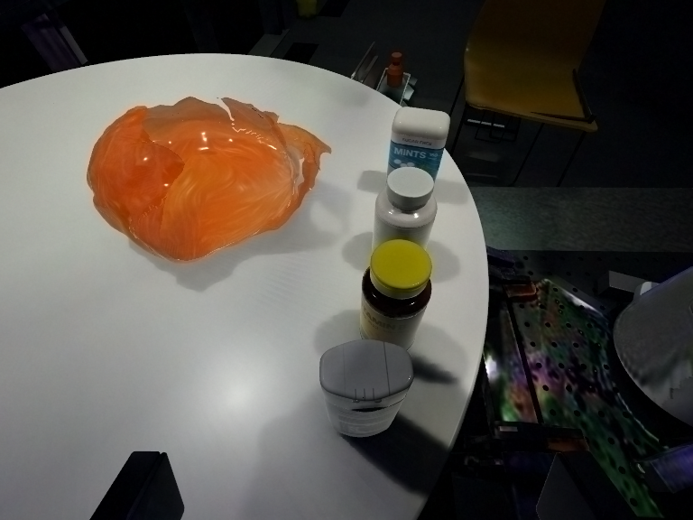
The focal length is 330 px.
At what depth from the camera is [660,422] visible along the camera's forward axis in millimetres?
345

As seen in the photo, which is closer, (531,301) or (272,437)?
(272,437)

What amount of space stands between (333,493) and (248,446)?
0.231 feet

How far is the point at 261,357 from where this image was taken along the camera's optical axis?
287 millimetres

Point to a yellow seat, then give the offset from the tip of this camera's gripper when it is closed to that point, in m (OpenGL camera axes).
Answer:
(508, 43), offset (0.595, 0.844, -1.129)

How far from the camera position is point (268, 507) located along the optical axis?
22.4 cm

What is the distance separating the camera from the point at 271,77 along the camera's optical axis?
60.6 cm

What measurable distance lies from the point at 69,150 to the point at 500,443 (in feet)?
2.226

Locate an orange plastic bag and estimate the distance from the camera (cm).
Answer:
(152,200), 28.9 cm

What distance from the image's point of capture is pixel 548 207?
0.540m

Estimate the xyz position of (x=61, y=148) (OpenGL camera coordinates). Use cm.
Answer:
(-41.3, 16.2, -47.8)

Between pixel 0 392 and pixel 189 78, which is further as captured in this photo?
pixel 189 78

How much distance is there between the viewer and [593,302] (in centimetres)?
42.7

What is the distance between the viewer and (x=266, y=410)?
26.2 centimetres

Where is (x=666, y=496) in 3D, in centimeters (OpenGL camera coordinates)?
(30.4, -22.4, -31.3)

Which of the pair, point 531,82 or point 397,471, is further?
point 531,82

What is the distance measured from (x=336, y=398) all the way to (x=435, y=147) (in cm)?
28.0

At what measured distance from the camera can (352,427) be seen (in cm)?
21.7

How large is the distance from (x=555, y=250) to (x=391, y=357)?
422 mm
